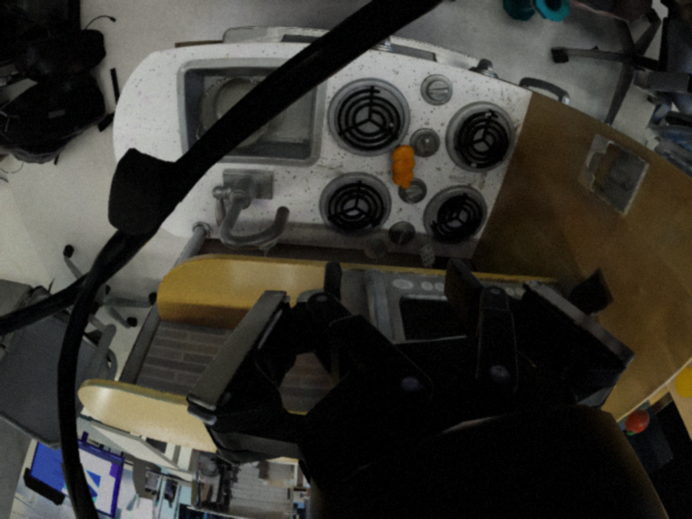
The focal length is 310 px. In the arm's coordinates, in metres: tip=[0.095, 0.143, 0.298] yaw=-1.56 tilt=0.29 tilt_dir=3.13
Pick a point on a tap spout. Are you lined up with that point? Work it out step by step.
Tap spout: at (264, 238)
Going straight down, the gripper lands at: (357, 116)
Gap right in the picture ~ -0.127 m
Gap up in the picture ~ -0.111 m
Picture right, in the arm's axes = (cos(yaw), sin(yaw)) = (cos(-1.56), sin(-1.56)) = (0.011, -1.000)
Picture up, in the arm's axes = (-sin(yaw), cos(yaw)) = (1.000, 0.011)
Move = gap right * picture right + gap up * picture up = -0.127 * (0.011, -1.000) + (-0.111) * (1.000, 0.011) = (-0.112, 0.126) m
Target = tip + move = (0.095, 0.143) + (-0.112, 0.126) = (-0.017, 0.269) m
Distance to move = sqrt((-0.112)**2 + 0.126**2) = 0.169 m
Lined up (within 0.02 m)? 0.169 >= 0.02, so no
